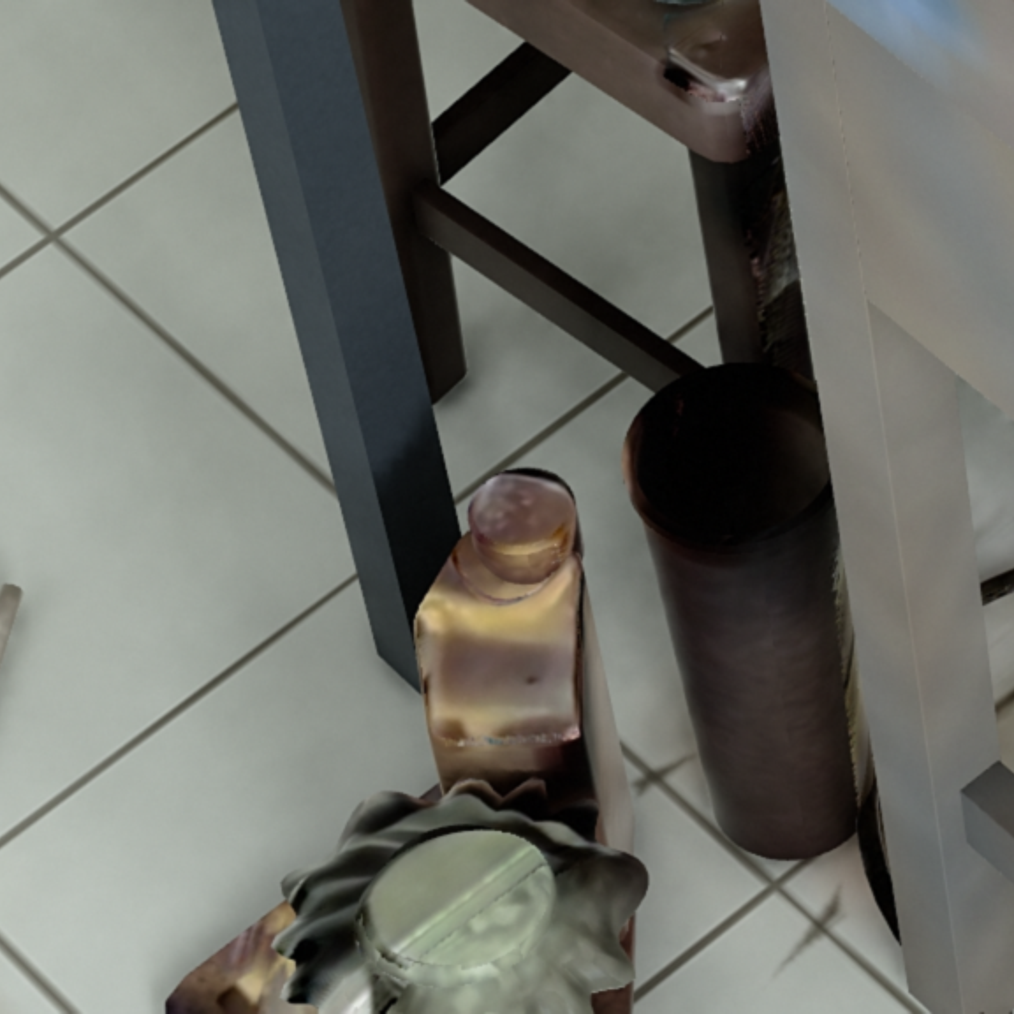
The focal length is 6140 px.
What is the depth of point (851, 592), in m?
2.791
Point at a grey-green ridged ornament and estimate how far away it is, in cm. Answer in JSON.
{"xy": [391, 912], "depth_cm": 289.4}
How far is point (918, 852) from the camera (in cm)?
293.0
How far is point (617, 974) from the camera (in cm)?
289.0
